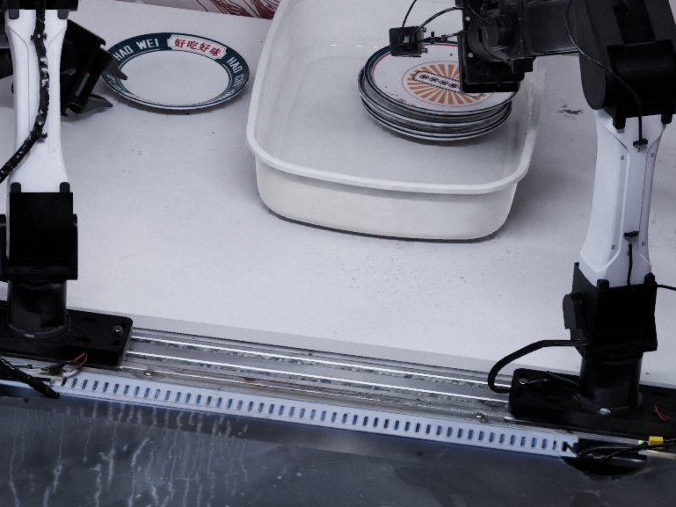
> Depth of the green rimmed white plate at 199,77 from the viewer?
442 cm from the camera.
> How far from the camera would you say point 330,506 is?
I'd estimate 371 cm.
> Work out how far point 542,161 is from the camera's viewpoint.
Depth: 431 cm.
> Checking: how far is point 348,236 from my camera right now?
Close to 414 cm.
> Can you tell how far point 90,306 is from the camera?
Roughly 399 cm from the viewpoint.
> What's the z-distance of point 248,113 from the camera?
418 cm.
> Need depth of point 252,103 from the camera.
About 420 cm from the camera.
